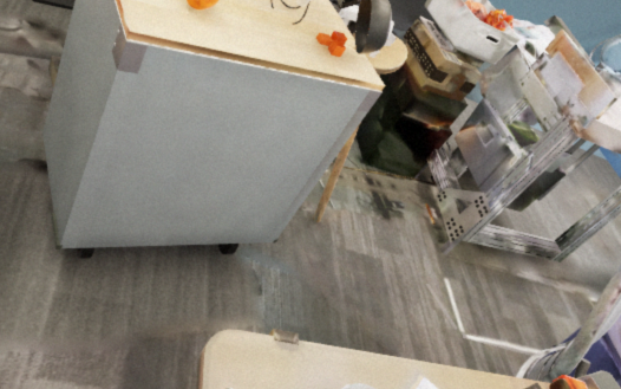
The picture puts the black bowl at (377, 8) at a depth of 4.5 feet.
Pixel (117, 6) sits 3.8 feet from the camera.
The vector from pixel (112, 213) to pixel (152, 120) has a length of 1.2 feet.
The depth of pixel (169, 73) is 3.9 feet.
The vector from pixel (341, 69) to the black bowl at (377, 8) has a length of 0.6 feet.
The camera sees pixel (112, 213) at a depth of 4.9 feet.
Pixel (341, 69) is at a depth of 4.7 feet.
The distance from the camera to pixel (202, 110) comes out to 4.3 feet.
